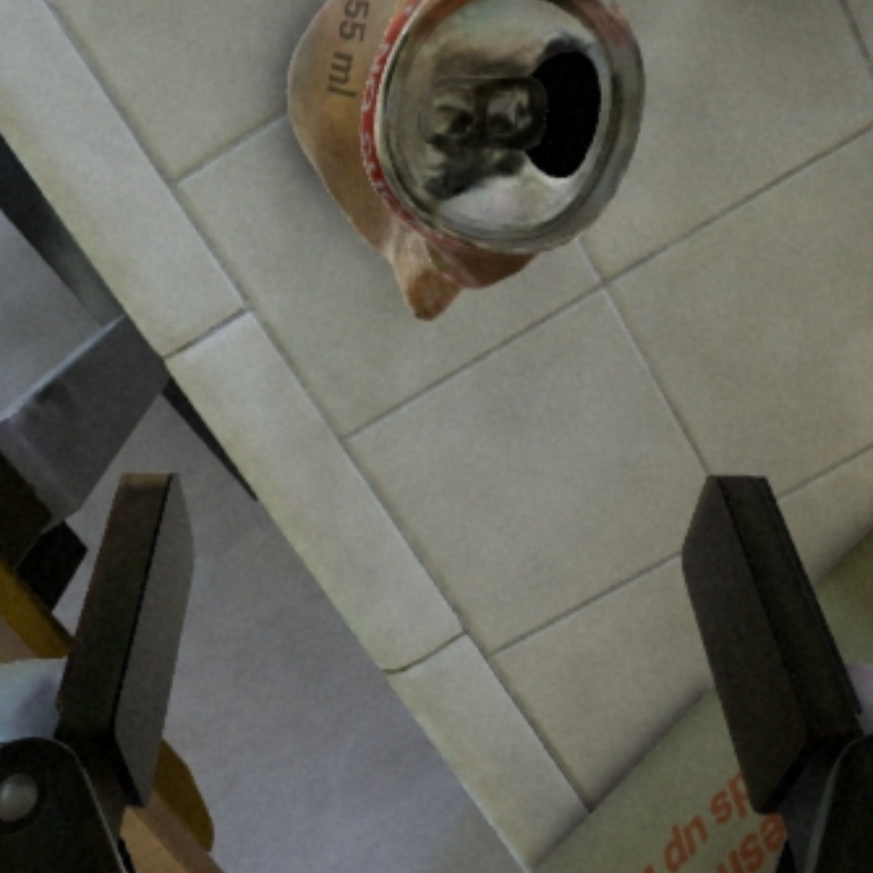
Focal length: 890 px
Q1. hmm, the can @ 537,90... left of my hand or right? Use a full sentence.
A1. Measured against the claw, the can lies right.

Q2. Is the fingertip distance to point 432,720 shorter than 650 millimeters?
A2. Yes.

Q3. Along the line the hand is pointing, how far ahead of the fingertips does the can lie? Use a full sentence.
A3. The can lies ahead of the gripper tips, along the gripper axis, by 63 millimeters.

